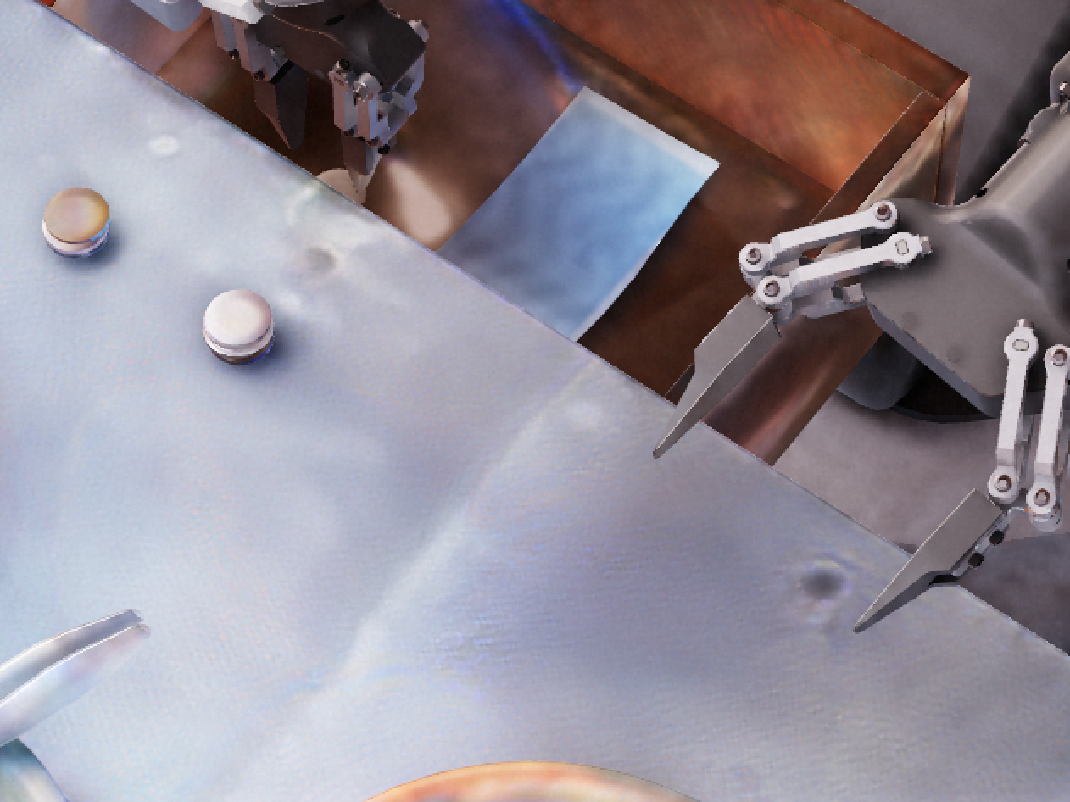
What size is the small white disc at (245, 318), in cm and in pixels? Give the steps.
Physical size ~ 2.4 cm
Edges: (205, 318), (271, 318)
Size in the image = 271 - 205 = 66 px
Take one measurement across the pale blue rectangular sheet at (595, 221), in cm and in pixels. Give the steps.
Physical size ~ 7.1 cm
Edges: (519, 164), (647, 260)
Size in the image = sqrt((647 - 519)**2 + (260 - 164)**2) = 160 px
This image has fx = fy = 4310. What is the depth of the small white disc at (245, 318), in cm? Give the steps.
Depth = focal length * physical size / size in the image = 4310 * 2.4 / 66 = 156.7 cm
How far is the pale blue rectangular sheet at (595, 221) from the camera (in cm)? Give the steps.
Depth = focal length * physical size / size in the image = 4310 * 7.1 / 160 = 191.3 cm
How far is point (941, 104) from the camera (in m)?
1.729
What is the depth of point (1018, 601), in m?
2.036
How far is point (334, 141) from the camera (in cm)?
186.1
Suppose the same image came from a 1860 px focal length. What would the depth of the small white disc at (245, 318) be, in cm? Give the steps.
Depth = focal length * physical size / size in the image = 1860 * 2.4 / 66 = 67.6 cm
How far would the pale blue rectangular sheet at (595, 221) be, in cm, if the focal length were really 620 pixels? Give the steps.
Depth = focal length * physical size / size in the image = 620 * 7.1 / 160 = 27.5 cm
